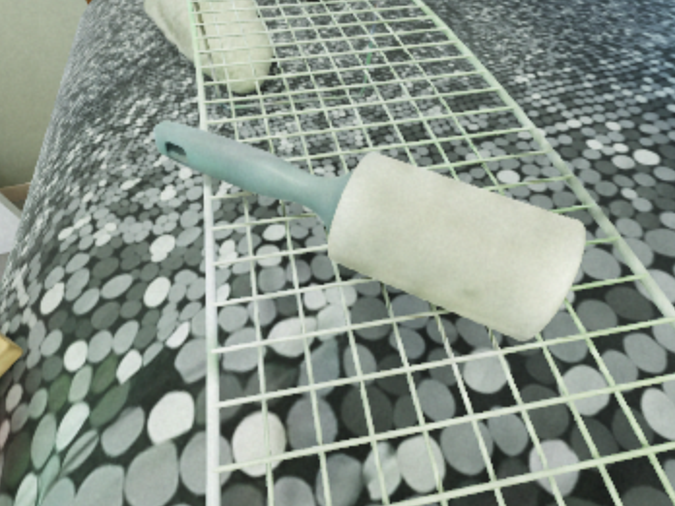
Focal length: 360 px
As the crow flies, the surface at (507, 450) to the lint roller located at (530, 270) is 23.2 cm.
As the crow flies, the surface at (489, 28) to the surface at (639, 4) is 28.6 cm.
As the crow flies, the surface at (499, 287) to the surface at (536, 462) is 24.3 cm.
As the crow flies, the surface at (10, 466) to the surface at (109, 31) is 78.9 cm.
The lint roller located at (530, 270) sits 15.1 cm from the camera.
